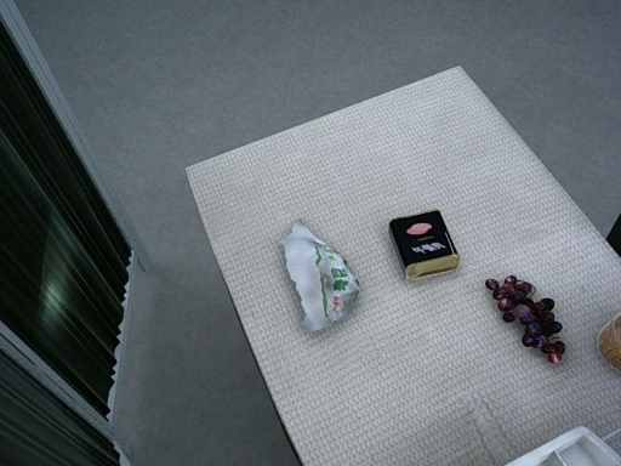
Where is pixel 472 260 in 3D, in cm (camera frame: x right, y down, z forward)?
(26.9, 4.5, 107.3)

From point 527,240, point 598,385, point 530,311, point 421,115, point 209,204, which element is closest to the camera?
point 598,385

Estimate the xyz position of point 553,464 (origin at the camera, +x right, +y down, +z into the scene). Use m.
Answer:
(0.261, 0.248, 0.692)

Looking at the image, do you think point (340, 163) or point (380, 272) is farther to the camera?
point (340, 163)

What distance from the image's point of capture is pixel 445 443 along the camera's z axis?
912mm

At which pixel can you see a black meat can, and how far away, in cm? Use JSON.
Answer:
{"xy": [411, 238], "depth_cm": 104.4}

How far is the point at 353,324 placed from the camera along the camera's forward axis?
102.4cm

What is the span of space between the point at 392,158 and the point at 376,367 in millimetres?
413

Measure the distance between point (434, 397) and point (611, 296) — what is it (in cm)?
33.2

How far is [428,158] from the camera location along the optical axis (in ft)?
3.94

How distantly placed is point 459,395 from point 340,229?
344 mm

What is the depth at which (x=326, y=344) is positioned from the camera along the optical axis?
3.310 feet

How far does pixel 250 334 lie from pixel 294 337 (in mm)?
70

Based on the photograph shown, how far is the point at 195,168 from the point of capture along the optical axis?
1.23 m

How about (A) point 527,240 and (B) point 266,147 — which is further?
(B) point 266,147

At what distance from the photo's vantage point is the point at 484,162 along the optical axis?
1.19m

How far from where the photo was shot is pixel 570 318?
3.292 ft

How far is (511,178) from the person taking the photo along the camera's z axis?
1160 mm
